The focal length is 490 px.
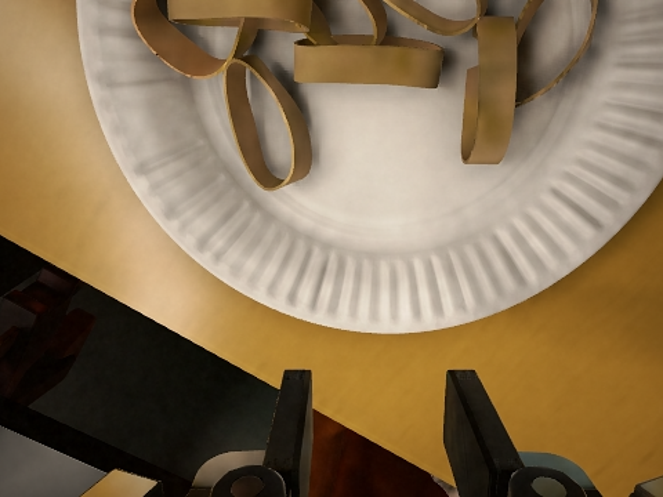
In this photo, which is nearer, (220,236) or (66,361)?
(220,236)

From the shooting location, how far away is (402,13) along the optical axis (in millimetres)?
176

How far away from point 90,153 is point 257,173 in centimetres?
7.2

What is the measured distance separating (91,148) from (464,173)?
0.513 ft

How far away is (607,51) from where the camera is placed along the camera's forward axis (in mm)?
185

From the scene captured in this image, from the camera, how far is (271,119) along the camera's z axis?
0.655ft

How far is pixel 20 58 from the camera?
19.6cm

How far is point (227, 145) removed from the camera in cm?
20.4

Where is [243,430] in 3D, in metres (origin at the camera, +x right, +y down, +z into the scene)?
(-0.206, 0.428, 1.166)

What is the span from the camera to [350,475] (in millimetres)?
475

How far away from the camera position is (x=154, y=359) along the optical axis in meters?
1.10

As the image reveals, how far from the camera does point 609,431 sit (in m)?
0.25

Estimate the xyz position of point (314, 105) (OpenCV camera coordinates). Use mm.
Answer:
(-7, -57, 197)

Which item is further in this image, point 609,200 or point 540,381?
point 540,381

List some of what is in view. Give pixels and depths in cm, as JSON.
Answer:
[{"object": "tan rubber band", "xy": [479, 112], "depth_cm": 17.7}]

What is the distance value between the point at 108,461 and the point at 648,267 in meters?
0.29

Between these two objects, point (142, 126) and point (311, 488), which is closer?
point (142, 126)

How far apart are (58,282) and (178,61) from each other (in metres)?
0.19
